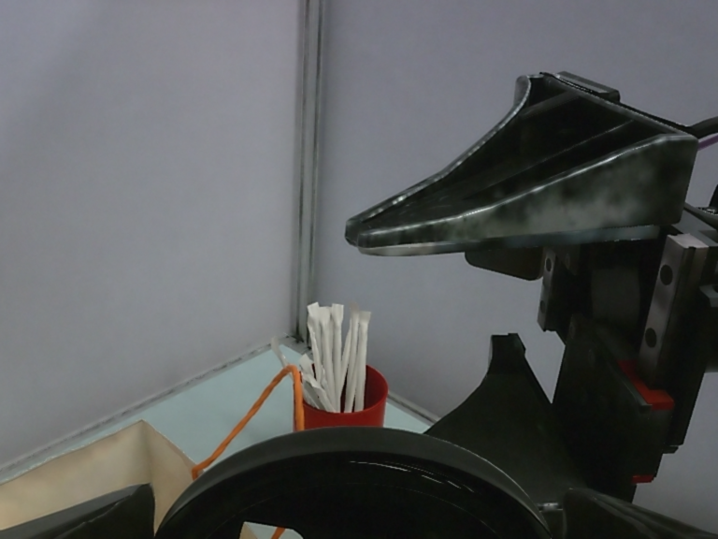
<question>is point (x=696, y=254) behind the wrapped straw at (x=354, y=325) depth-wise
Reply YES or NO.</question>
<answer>NO</answer>
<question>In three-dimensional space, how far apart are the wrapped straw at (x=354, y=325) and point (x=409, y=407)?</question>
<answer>27.3 centimeters</answer>
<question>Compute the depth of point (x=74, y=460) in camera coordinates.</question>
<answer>37.4 centimeters</answer>
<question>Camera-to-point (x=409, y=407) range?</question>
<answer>90.9 centimeters</answer>
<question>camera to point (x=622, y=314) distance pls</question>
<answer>20.1 centimeters</answer>
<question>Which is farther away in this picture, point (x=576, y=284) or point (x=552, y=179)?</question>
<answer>point (x=576, y=284)</answer>
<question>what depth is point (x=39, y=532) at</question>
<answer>8.3 centimeters</answer>
